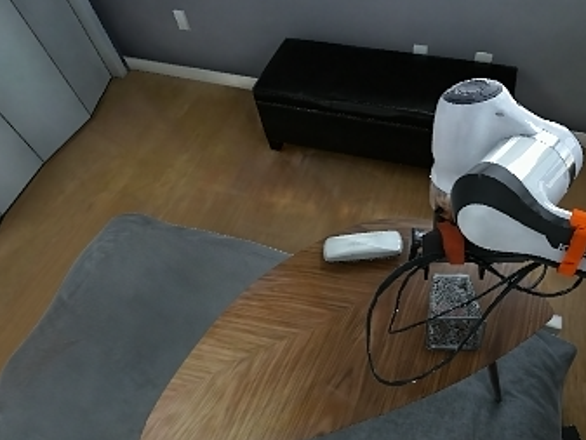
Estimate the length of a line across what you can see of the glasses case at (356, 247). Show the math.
Physical size ≈ 16.5 cm
Edge pixels: (323, 251), (403, 242)
Apparent size = √((403 - 323)² + (251 - 242)²) = 81 px
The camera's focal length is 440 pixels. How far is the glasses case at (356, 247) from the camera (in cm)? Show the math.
Depth = focal length · physical size / apparent size = 440 · 16.5 / 81 = 89.6 cm
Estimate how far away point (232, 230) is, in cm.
217.4
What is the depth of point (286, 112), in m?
2.182
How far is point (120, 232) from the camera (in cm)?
161.8
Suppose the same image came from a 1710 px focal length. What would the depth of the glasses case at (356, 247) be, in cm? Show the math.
Depth = focal length · physical size / apparent size = 1710 · 16.5 / 81 = 348.3 cm
